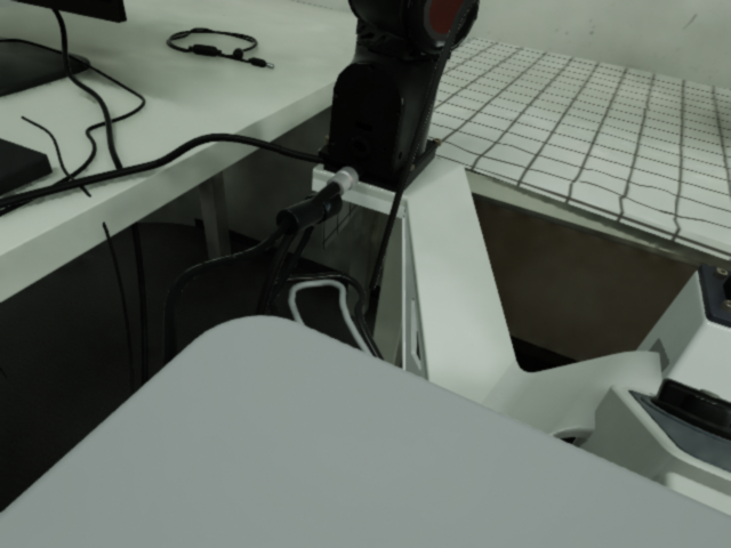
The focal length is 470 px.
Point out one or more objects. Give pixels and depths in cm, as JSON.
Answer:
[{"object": "looped black cable", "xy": [240, 54], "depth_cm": 66.6}]

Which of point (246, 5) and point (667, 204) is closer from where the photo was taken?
point (667, 204)

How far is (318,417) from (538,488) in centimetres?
7.4

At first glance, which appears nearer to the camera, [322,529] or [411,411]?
[322,529]

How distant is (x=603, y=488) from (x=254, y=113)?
49.4cm

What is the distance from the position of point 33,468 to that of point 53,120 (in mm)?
796

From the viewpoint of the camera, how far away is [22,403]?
40.95 inches

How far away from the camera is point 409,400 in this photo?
17.0 centimetres

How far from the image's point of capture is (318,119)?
1193 mm

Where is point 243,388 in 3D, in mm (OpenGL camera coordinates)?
(-43, -41, -167)

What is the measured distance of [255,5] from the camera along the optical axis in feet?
3.211

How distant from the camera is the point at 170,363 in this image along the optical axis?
0.172 meters

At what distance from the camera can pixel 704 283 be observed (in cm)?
32.5

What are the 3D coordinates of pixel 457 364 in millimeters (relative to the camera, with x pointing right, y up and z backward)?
(65, -64, -330)

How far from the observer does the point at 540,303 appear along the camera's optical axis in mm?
1207

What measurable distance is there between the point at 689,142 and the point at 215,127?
1.869ft

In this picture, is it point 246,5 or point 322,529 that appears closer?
point 322,529

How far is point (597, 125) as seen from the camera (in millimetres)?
600
